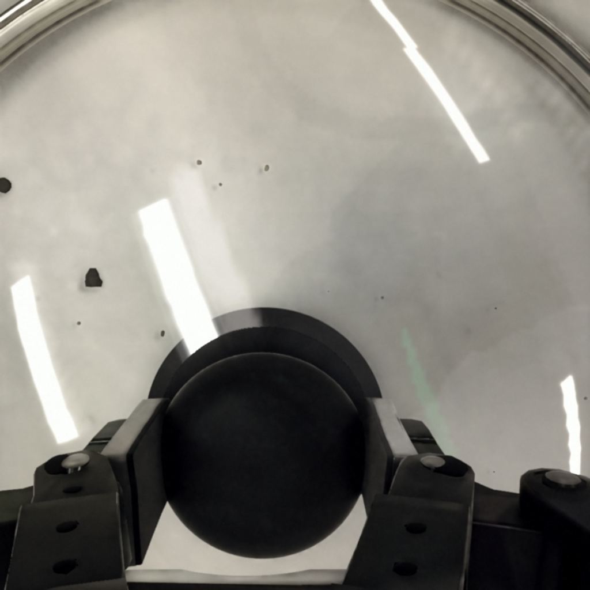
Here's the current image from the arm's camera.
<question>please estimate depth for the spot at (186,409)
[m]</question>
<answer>0.137 metres.</answer>
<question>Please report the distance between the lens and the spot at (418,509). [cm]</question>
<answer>8.3 centimetres.</answer>
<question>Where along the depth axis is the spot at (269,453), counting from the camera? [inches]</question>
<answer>5.3 inches.</answer>
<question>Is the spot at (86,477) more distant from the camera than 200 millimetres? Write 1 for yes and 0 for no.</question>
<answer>0</answer>
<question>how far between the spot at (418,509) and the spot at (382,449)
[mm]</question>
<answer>38 millimetres.</answer>
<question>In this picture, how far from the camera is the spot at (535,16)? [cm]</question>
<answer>16.6 centimetres.</answer>
